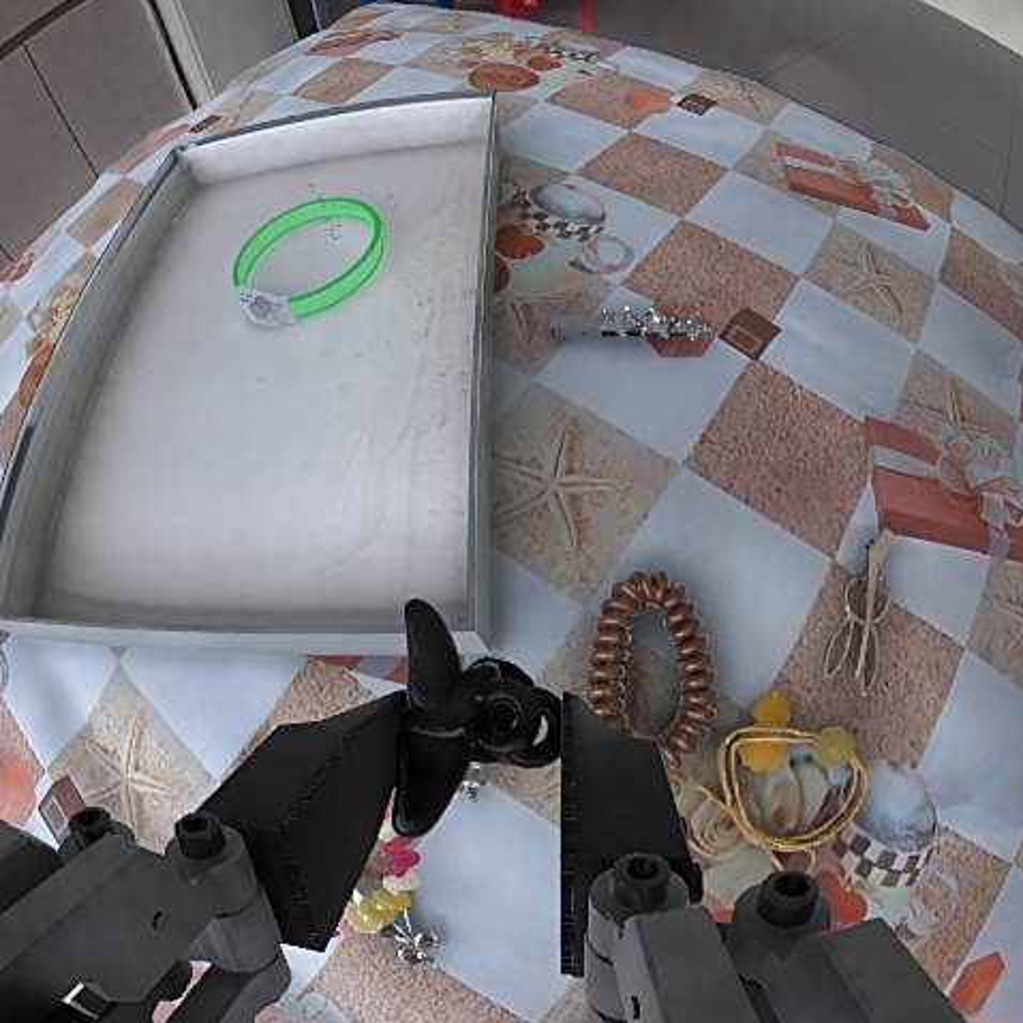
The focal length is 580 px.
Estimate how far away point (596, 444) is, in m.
0.21
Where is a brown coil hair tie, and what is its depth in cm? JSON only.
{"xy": [653, 591], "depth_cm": 18.1}
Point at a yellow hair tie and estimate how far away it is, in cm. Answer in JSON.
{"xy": [767, 735], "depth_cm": 16.9}
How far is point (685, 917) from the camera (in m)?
0.03
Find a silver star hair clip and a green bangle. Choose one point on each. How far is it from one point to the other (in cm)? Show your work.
Silver star hair clip: at (668, 326), depth ~ 22.9 cm
Green bangle: at (257, 307), depth ~ 22.2 cm
Offset in the image plane ~ 18.1 cm
Depth offset = 22.9 - 22.2 = 0.7 cm
Distance = sqrt(offset in the image plane**2 + depth offset**2) = sqrt(18.1**2 + 0.7**2) = 18.1 cm
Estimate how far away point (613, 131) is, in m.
0.30
